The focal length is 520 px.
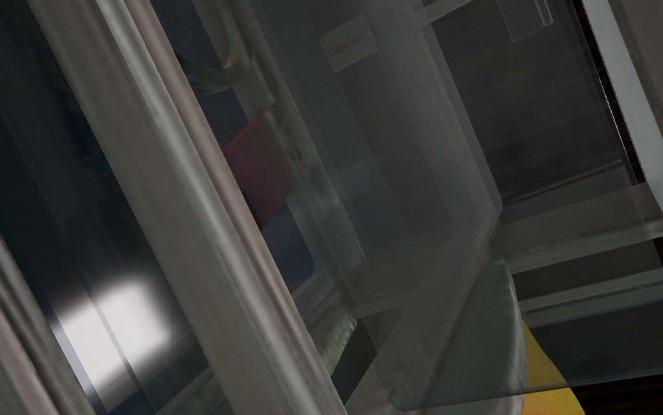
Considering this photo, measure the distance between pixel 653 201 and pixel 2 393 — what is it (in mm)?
181

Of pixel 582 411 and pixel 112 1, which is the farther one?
pixel 582 411

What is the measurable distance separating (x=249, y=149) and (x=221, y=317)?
0.106 meters

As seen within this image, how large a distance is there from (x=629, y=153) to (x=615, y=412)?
14.05 inches

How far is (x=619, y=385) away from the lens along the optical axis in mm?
726

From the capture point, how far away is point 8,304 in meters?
0.106

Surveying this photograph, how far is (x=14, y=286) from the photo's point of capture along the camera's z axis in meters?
0.108

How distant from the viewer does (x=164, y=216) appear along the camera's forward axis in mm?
71

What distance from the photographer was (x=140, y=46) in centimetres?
6.9

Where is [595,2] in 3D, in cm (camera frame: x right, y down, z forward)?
(5.4, -4.2, 10.7)

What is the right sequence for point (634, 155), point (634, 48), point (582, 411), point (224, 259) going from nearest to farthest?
1. point (634, 48)
2. point (224, 259)
3. point (582, 411)
4. point (634, 155)

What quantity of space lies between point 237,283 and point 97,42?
0.036 m

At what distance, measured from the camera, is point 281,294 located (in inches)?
3.14

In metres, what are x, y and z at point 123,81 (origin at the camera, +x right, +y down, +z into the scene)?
(-0.027, -0.016, 0.067)

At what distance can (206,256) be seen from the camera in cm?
7.0

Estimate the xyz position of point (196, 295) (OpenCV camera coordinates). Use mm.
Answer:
(-19, 12, 73)

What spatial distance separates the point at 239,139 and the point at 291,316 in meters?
0.100

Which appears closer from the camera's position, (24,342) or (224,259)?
(224,259)

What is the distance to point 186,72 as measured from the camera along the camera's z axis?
0.513ft

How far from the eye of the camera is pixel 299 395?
72 mm

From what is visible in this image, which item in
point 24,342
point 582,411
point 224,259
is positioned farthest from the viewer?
point 582,411

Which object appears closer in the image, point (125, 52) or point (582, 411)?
point (125, 52)
